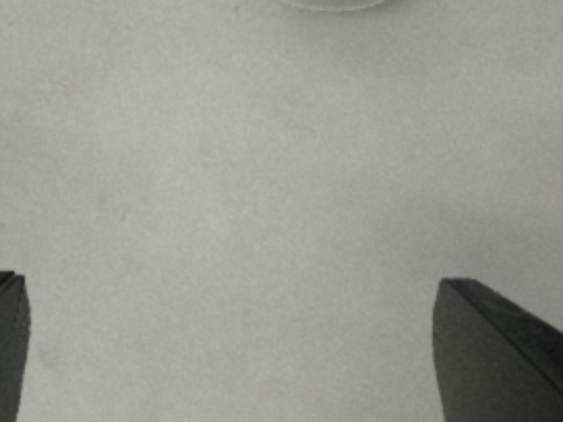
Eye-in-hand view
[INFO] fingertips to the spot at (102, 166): 146 mm.
